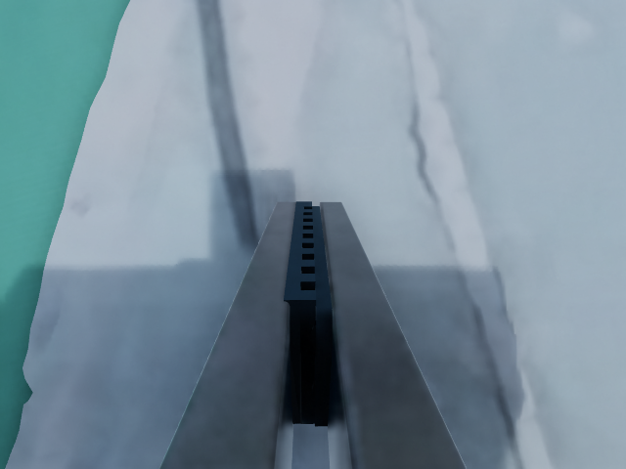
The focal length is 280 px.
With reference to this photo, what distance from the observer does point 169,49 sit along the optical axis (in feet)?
0.33

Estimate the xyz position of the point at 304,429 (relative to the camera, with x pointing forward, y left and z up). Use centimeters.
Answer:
(9.2, 0.3, -6.5)

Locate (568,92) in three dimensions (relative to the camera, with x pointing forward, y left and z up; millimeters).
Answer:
(106, -98, 54)

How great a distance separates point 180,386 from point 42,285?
6.0 cm

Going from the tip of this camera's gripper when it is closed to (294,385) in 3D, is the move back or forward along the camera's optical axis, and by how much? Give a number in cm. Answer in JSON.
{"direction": "back", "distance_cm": 4.1}

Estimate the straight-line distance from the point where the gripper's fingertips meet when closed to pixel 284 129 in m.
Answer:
0.05

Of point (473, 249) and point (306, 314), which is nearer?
point (306, 314)

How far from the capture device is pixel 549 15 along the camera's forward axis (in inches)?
4.30

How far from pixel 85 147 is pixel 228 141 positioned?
4.9cm

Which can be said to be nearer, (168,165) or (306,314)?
(306,314)

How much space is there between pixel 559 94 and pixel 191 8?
144 mm

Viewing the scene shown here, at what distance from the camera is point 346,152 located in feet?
0.33

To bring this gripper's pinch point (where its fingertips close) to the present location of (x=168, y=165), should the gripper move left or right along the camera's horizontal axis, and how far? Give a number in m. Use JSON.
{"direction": "left", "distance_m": 0.051}

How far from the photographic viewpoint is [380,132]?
0.10 meters

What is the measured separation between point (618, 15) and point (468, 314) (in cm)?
13.5

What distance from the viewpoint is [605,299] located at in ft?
0.32

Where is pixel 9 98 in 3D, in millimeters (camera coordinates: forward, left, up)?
(107, 118, 53)

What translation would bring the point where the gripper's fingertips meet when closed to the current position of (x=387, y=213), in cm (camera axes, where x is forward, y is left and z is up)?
(2.5, -2.8, 1.0)

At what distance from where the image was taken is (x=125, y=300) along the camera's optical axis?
95mm

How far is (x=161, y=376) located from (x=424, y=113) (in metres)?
0.13

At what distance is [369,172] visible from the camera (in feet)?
0.33

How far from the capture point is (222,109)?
10.4cm

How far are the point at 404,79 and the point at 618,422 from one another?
139 mm

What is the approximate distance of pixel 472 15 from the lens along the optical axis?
0.11 m
